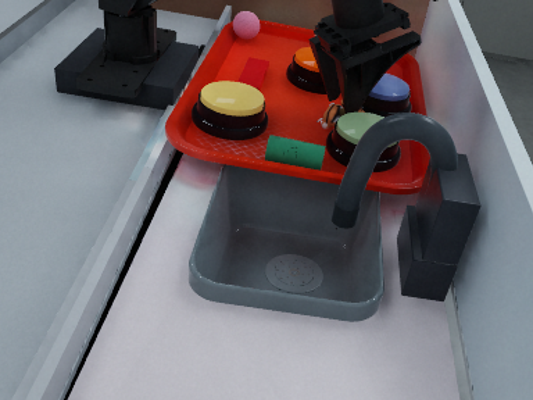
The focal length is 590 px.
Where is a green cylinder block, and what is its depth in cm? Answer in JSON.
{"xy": [300, 154], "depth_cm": 61.0}
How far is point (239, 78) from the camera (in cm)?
74.8
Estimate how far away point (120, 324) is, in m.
0.455
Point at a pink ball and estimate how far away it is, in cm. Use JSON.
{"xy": [242, 22], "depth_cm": 86.1}
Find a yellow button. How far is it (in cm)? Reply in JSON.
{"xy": [224, 115], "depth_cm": 63.5}
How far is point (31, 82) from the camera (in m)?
0.727
